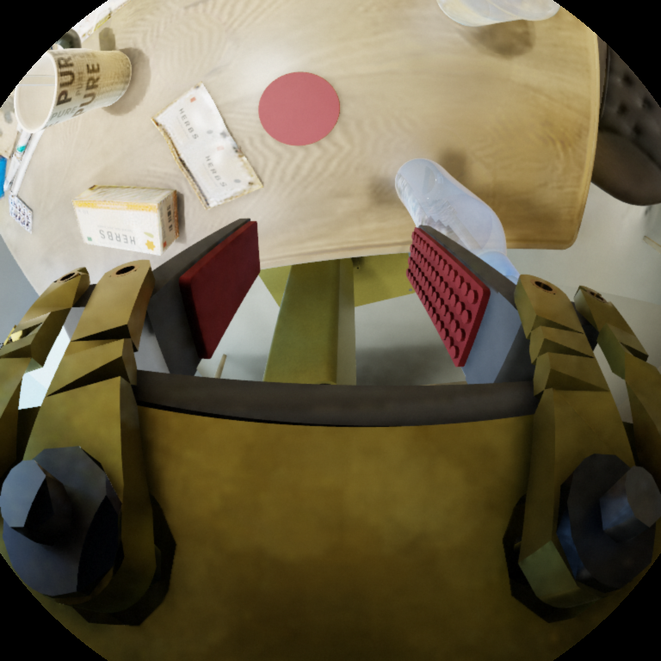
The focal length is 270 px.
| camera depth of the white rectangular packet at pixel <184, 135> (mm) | 234 |
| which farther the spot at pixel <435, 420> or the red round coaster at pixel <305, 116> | red round coaster at pixel <305, 116> |
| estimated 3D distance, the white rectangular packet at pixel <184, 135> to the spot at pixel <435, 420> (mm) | 367 |
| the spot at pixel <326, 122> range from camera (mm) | 237 |
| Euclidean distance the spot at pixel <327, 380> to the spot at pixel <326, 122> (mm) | 353 |
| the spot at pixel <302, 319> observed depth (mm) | 541 |
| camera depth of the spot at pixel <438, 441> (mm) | 21 |
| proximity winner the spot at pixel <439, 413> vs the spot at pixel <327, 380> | spot at pixel <439, 413> |
